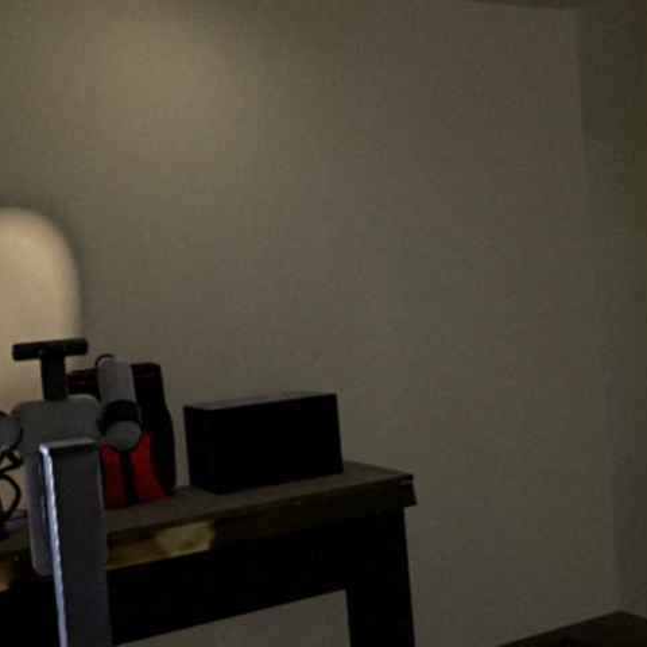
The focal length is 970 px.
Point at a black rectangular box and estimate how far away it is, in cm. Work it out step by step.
Pixel: (274, 454)
Opposite edges: (187, 451), (339, 432)
Size in pixels = sqrt((339 - 187)^2 + (451 - 432)^2) = 153 px
True size ≈ 54.3 cm
Distance = focal length * true size / size in pixels = 970 * 54.3 / 153 = 344.3 cm
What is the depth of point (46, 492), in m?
2.27
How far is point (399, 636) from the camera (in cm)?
343.3
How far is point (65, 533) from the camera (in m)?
2.18
